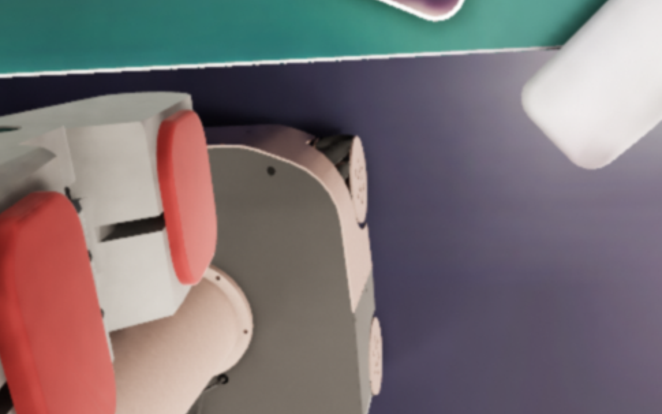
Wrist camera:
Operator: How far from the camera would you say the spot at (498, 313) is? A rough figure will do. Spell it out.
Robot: One hundred fifteen centimetres
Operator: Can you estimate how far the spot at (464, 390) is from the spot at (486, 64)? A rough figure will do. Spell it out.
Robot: Sixty centimetres
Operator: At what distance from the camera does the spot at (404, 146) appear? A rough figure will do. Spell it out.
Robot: One hundred eleven centimetres
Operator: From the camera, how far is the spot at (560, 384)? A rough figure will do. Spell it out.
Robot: One hundred sixteen centimetres
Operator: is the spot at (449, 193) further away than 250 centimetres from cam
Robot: Nope
